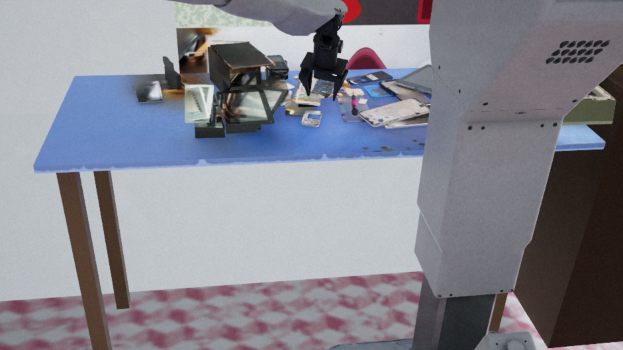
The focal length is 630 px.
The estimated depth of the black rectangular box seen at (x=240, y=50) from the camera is 163 cm.
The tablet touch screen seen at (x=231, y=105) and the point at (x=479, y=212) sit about 65 cm from each other.
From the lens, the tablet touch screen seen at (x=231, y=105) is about 149 cm away.
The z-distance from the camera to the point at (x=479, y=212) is 113 cm.
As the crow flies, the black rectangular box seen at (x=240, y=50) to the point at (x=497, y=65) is 89 cm.
